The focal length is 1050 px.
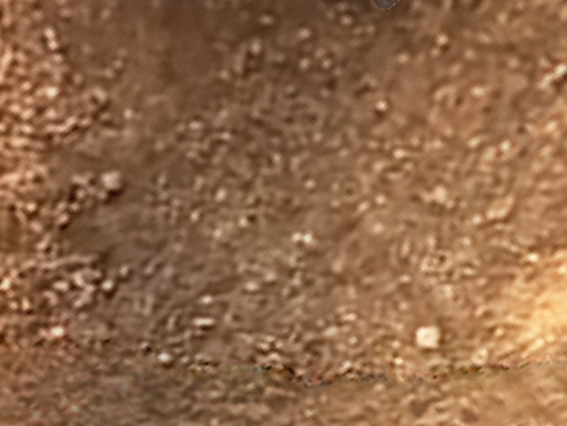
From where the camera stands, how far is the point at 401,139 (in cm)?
28.3

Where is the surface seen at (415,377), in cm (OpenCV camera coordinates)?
(3.6, 4.6, 30.5)

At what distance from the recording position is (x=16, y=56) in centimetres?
25.9

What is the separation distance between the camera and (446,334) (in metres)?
0.302

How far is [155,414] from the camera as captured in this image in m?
0.298

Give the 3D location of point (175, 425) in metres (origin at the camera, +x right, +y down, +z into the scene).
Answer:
(-0.031, 0.061, 0.300)

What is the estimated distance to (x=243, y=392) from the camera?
0.300 metres

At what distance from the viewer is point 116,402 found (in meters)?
0.294

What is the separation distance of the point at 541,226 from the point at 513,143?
2.5 cm

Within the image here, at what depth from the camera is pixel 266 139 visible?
27.7cm

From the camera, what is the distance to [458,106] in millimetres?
282

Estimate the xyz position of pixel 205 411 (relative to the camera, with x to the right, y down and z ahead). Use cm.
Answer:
(-2.2, 5.6, 30.0)

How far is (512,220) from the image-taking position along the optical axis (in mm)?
294
